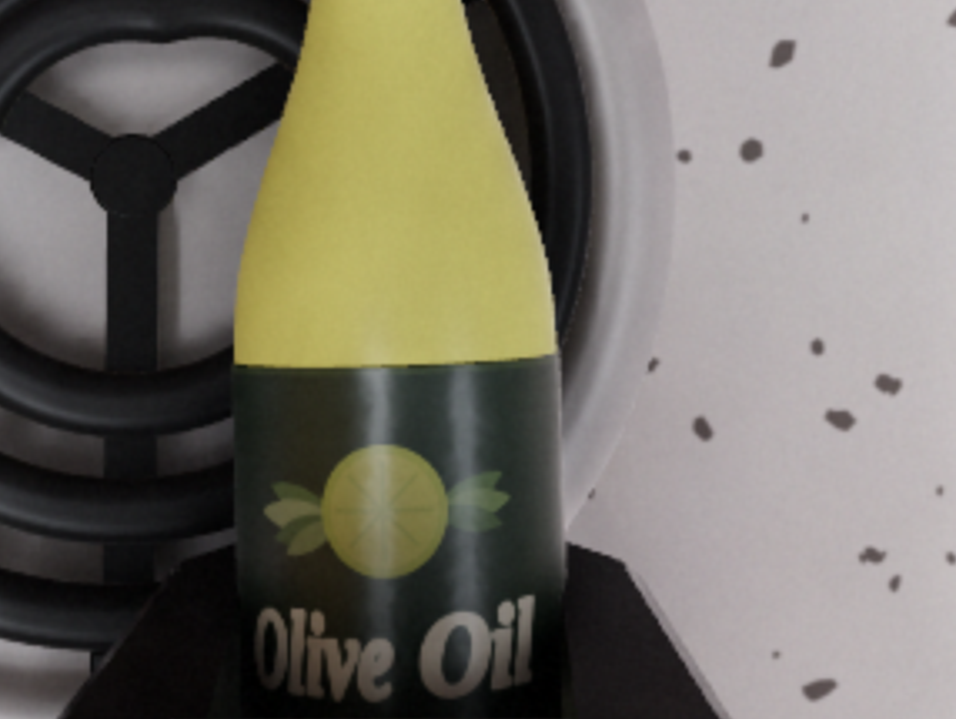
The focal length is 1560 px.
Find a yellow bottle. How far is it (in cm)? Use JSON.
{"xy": [379, 540], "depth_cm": 14.1}
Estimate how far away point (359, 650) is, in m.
0.140
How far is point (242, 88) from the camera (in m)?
0.179
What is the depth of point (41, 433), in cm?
18.1
